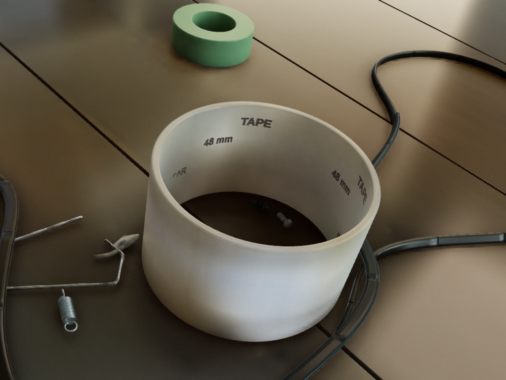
teleop here, will the green tape roll at column 204, row 24 fit between the pads at 2 cm open? (yes/no) Answer: no
Of the two, the white tape roll at column 338, row 179 and the green tape roll at column 204, row 24, which one is farther back? Answer: the green tape roll
Give your best guess for how wide the white tape roll at column 338, row 179 is. Answer in centimetres. Answer: 7.9 cm
how far the white tape roll at column 338, row 179 from the green tape roll at column 204, row 24
Answer in centimetres. Answer: 18.5 cm
